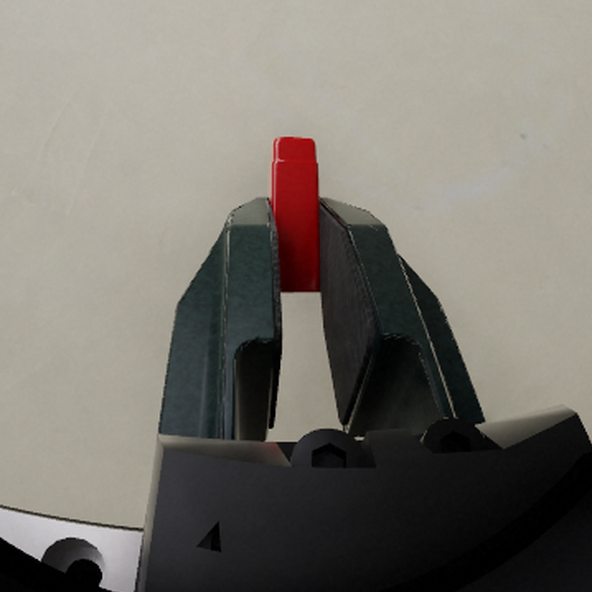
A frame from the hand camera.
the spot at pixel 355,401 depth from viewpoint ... 7 cm
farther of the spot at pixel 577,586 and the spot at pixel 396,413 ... the spot at pixel 396,413
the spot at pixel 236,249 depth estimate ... 7 cm
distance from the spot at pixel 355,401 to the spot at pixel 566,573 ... 6 cm
